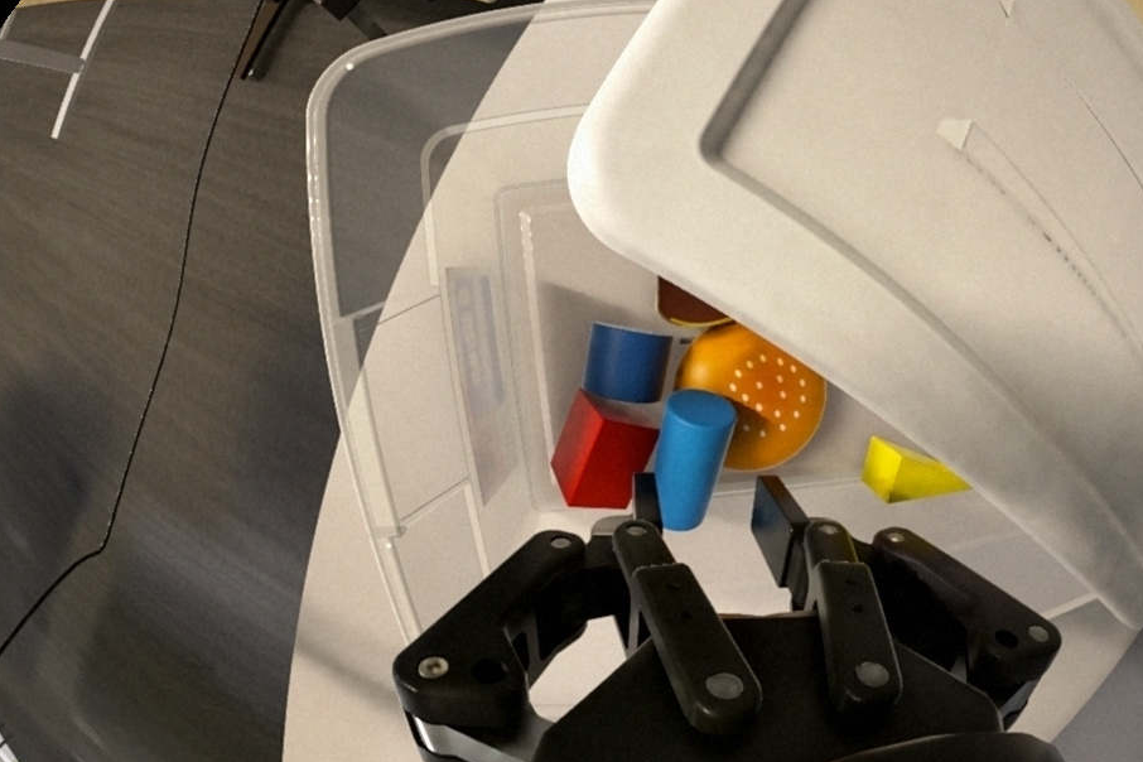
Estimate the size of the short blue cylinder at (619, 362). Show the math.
Physical size ≈ 3.5 cm
Endpoints: (586, 357), (667, 371)
Size in the image = √((667 − 586)² + (371 − 357)²) = 82 px
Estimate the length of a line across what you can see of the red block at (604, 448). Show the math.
Physical size ≈ 5.0 cm
Endpoints: (581, 508), (622, 403)
Size in the image = √((622 − 581)² + (508 − 403)²) = 113 px
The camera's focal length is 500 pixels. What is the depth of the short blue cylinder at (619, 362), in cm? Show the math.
Depth = focal length × physical size / size in the image = 500 × 3.5 / 82 = 21.3 cm
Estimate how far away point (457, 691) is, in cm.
7.1
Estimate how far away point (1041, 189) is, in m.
0.09
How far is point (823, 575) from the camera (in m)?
0.10
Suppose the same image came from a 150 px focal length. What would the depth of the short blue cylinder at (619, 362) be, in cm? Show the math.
Depth = focal length × physical size / size in the image = 150 × 3.5 / 82 = 6.4 cm
